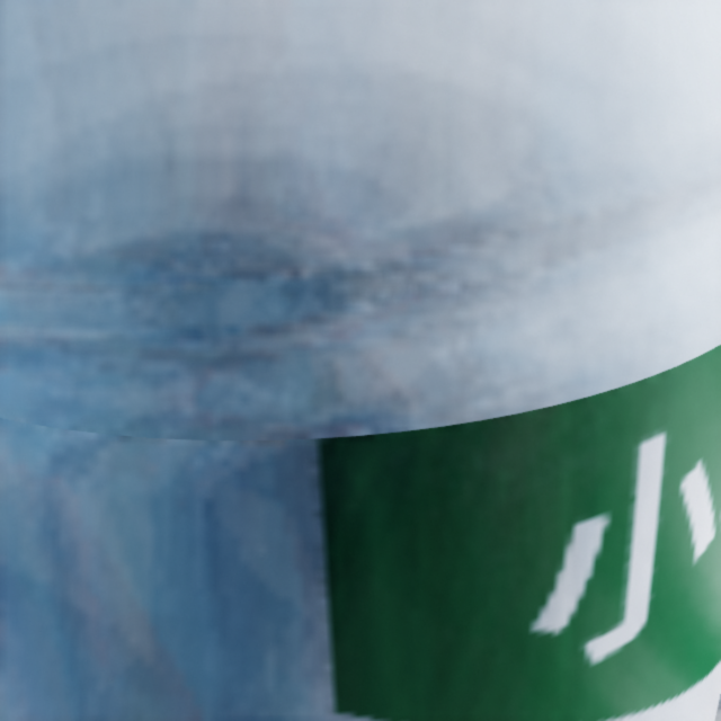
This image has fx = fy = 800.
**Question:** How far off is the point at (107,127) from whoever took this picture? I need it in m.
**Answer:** 0.025 meters.

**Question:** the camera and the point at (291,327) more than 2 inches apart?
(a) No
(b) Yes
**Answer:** a

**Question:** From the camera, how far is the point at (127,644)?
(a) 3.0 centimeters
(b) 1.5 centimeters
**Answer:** a

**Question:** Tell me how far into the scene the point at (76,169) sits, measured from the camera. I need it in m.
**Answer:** 0.025 meters.

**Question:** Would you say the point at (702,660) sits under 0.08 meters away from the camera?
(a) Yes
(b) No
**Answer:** a

